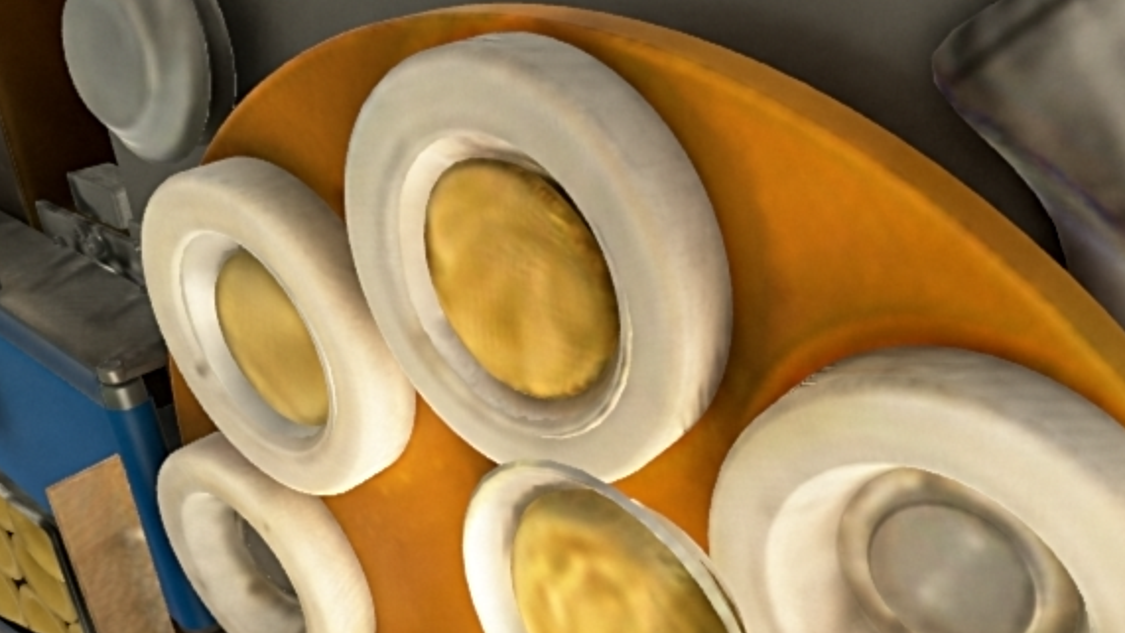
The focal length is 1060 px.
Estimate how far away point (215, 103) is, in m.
0.371
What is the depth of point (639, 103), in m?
0.213
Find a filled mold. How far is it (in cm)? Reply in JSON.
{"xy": [213, 284], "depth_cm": 33.1}
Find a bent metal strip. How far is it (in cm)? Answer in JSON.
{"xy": [119, 551], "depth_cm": 38.7}
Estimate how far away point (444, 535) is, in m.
0.336
